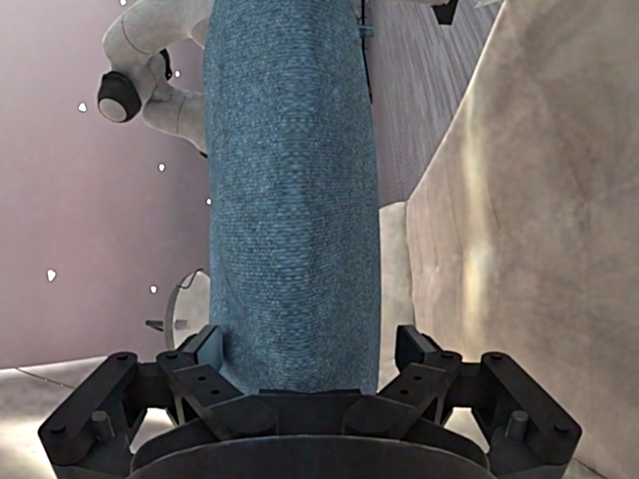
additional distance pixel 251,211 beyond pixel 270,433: 2.2 in
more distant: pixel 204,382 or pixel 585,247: Pixel 585,247
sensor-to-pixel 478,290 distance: 20.2 in
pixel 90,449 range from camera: 2.3 in
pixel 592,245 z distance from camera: 9.1 in
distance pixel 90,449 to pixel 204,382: 1.5 in
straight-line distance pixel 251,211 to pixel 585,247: 11.9 in
